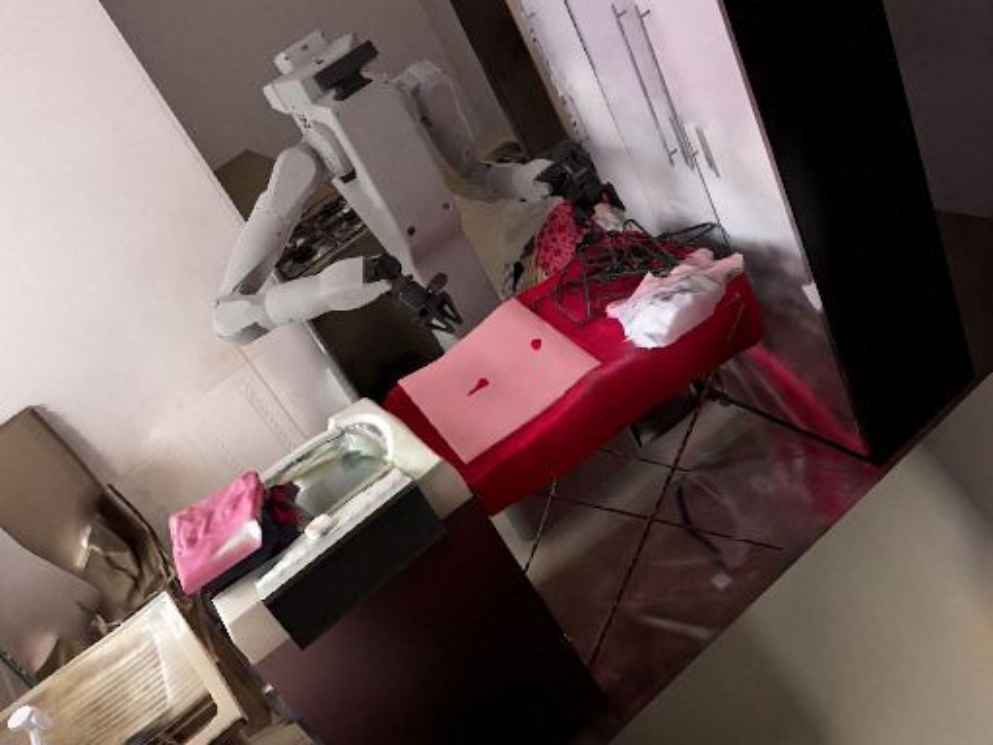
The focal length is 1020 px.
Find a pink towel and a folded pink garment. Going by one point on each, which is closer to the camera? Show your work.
Pink towel: at (512, 354), depth ≈ 258.5 cm
Folded pink garment: at (206, 548), depth ≈ 211.1 cm
Comparison: 211.1 < 258.5
Answer: folded pink garment
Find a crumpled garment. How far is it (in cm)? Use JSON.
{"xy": [652, 311], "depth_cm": 235.8}
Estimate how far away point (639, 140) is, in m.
2.771
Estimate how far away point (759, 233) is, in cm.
258.7
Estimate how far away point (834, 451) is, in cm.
302.4
